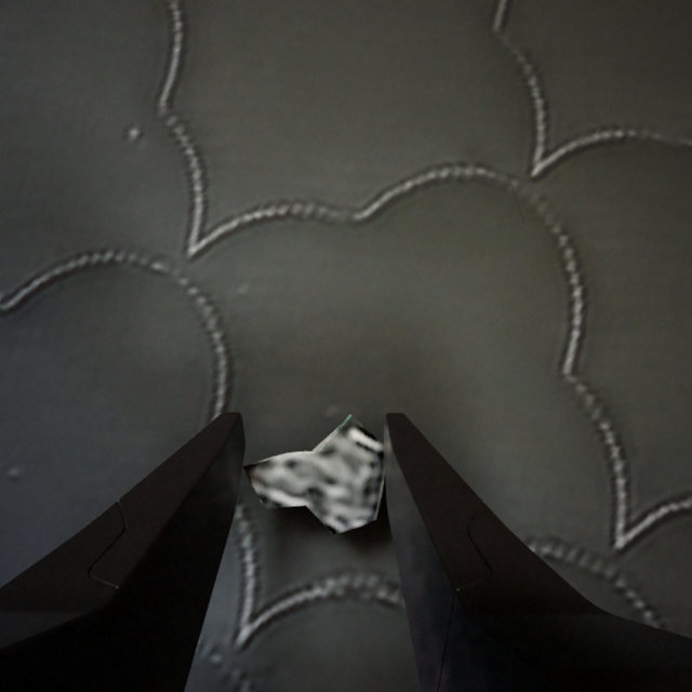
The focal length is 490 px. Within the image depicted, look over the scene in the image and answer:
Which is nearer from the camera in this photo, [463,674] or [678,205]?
[463,674]

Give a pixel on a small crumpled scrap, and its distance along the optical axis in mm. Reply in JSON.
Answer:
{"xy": [358, 478], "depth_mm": 108}

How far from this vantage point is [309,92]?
6.34 inches

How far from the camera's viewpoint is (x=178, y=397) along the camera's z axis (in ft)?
0.494

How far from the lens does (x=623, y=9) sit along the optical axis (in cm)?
16.4

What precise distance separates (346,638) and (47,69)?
0.678ft

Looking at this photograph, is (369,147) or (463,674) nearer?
(463,674)

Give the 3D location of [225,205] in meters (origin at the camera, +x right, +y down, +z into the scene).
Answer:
(-0.039, -0.045, 0.157)

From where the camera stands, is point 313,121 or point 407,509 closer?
point 407,509

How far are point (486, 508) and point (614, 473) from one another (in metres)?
0.092

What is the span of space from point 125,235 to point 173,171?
26mm

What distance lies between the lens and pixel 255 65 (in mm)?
163

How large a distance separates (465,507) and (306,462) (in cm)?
4.5

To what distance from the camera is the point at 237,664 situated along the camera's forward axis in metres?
0.141

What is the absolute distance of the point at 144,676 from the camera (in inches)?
2.70

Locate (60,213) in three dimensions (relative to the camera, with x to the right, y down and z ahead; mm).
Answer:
(-93, -43, 158)

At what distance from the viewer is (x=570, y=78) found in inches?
6.35

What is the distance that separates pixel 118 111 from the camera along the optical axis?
16.2cm
